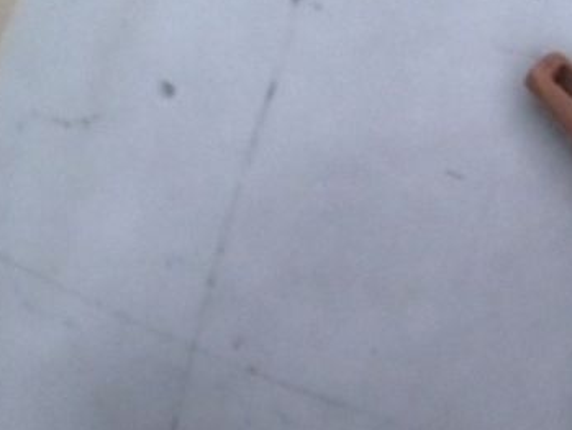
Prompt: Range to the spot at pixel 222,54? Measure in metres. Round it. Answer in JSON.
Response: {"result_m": 0.19}

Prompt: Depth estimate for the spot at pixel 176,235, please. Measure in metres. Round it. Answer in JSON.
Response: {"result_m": 0.19}

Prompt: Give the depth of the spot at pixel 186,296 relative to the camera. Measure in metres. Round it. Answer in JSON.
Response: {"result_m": 0.19}

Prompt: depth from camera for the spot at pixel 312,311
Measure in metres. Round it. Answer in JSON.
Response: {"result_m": 0.17}

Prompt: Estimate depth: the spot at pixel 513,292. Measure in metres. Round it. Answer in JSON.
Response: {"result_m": 0.16}

